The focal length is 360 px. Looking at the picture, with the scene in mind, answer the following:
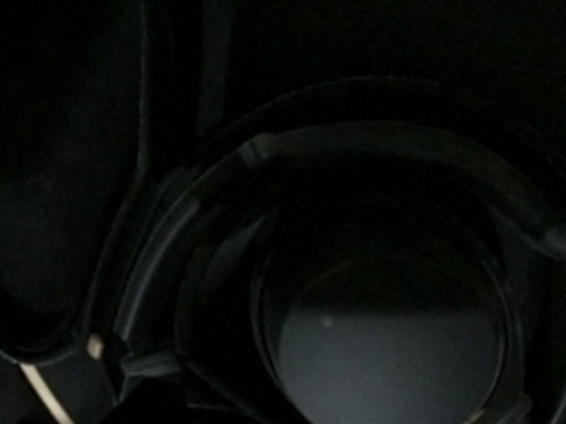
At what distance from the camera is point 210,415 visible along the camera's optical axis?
0.10m

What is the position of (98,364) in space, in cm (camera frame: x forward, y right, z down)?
(17.0, -10.2, 8.3)

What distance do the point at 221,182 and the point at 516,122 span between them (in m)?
0.09

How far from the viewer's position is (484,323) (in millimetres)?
75

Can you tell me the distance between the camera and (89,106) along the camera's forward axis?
0.14m

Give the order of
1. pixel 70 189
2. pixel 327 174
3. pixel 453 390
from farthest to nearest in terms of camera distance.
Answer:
pixel 70 189 → pixel 327 174 → pixel 453 390

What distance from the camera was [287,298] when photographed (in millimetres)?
89

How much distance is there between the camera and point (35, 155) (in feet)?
0.51

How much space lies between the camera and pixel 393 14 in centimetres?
12.1

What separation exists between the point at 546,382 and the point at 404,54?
137 mm

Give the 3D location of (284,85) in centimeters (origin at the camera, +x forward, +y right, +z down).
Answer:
(13.3, 0.0, -4.8)

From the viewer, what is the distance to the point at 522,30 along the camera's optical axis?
0.360ft

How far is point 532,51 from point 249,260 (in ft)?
0.46

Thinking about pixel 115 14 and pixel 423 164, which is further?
pixel 115 14

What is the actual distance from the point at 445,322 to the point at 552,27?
0.13m

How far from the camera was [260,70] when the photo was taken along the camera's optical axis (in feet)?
0.44

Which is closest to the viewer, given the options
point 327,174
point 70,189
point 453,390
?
point 453,390

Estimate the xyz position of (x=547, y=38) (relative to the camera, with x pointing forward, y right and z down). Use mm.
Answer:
(107, 107, -70)

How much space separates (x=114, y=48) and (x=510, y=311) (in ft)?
0.59

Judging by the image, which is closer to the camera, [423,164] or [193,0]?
[423,164]

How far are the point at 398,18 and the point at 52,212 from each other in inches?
6.99

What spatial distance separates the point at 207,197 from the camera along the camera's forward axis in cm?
9.9

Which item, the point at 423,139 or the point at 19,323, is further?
the point at 19,323
